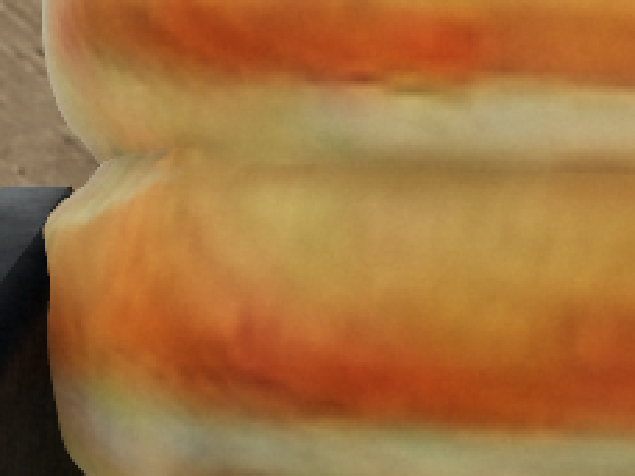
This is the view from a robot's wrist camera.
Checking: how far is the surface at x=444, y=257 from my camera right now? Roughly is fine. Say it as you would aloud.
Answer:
Four inches
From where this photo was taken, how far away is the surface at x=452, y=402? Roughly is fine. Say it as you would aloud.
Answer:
Four inches
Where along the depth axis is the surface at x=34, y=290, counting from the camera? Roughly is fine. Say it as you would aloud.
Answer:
Four inches
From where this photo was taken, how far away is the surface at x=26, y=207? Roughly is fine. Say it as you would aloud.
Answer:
Five inches
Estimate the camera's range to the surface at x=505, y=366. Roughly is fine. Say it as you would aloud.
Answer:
Four inches
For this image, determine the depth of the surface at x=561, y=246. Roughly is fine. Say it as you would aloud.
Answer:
Four inches
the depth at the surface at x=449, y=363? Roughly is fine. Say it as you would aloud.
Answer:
Four inches
